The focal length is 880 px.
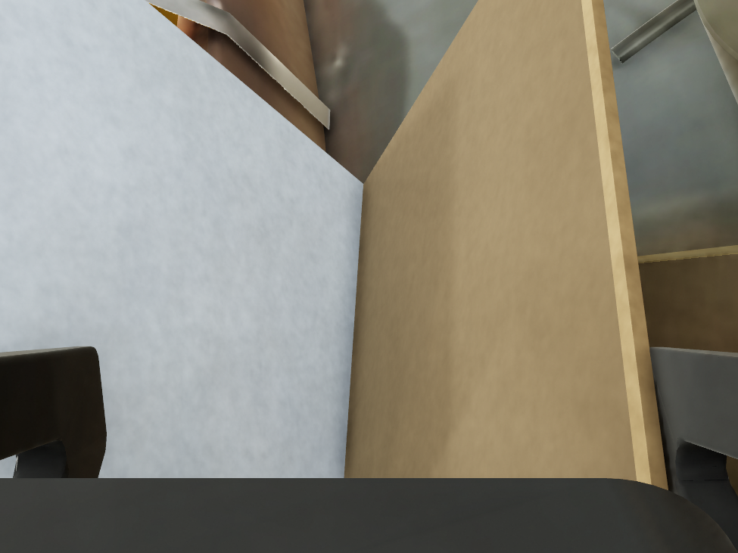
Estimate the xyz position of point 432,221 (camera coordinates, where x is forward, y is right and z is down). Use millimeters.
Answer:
(186, 14, -12)

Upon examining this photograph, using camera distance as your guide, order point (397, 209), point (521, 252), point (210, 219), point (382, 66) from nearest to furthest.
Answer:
point (521, 252)
point (210, 219)
point (397, 209)
point (382, 66)

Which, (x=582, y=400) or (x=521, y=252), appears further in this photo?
(x=521, y=252)

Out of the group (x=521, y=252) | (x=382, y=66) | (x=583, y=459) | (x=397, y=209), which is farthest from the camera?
(x=382, y=66)

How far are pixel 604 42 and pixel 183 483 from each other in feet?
0.388

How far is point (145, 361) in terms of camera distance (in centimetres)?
16.6

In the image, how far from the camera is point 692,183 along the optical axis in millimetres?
241

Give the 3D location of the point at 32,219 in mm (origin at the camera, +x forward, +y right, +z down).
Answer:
(152, -58, -10)

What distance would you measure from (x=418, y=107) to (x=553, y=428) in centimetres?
11.1

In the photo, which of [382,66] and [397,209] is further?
[382,66]

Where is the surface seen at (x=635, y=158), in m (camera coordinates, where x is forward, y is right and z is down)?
(0.255, 0.078, -0.034)

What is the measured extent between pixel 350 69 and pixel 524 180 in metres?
0.213

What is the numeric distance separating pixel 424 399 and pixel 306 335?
48mm

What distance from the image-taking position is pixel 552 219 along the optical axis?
0.135 m

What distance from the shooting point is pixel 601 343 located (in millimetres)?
115

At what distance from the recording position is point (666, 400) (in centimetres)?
10.2

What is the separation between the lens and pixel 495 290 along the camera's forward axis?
0.149 metres

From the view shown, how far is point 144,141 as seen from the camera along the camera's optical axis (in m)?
0.179

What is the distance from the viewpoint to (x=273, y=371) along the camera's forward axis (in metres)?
0.196

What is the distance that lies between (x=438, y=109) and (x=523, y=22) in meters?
0.039

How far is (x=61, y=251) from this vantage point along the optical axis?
15.5 cm

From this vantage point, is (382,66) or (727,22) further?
(382,66)

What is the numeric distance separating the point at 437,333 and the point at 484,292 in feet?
0.067
